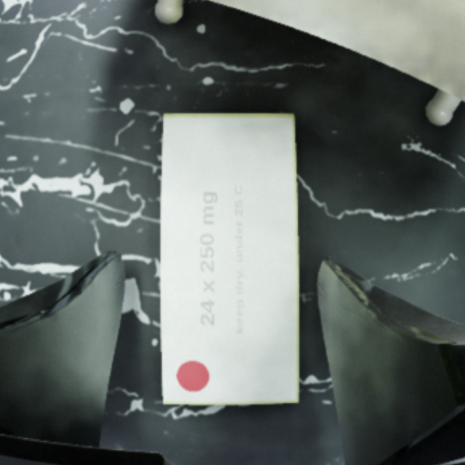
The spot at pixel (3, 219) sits 99 mm from the gripper's fingertips.
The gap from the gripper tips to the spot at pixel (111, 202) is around 55 mm.
